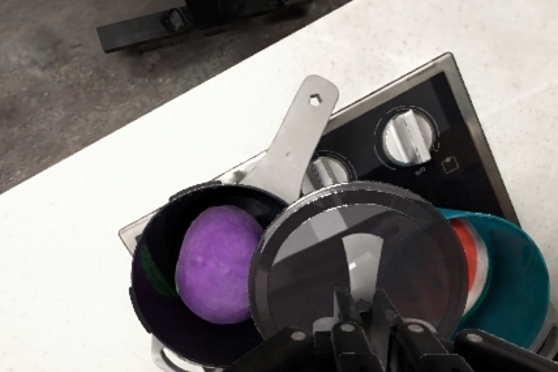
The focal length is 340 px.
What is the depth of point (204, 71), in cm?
107.7
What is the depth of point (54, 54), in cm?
104.6
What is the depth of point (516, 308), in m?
0.240
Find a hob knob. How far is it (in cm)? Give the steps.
Location: (417, 137)
Opposite edges: (400, 113), (413, 165)
Apparent span = √((413 − 400)² + (165 − 113)²) = 54 px
Physical span ≈ 4.2 cm
Distance from the camera = focal length × physical span ÷ apparent span = 340 × 4.2 ÷ 54 = 26.4 cm
